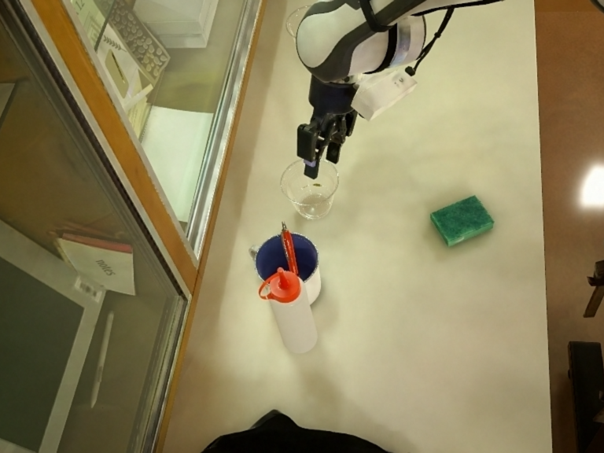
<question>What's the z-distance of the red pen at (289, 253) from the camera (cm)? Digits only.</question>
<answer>112.9</answer>
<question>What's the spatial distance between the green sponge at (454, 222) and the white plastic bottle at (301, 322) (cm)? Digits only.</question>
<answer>31.7</answer>
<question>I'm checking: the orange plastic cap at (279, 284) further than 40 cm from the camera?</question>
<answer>yes</answer>
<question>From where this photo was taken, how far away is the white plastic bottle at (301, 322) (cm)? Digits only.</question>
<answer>104.2</answer>
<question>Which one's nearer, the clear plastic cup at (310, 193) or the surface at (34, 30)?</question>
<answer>surface at (34, 30)</answer>
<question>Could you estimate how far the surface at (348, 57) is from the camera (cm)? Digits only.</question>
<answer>92.8</answer>
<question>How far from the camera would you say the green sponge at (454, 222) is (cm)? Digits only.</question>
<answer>119.0</answer>
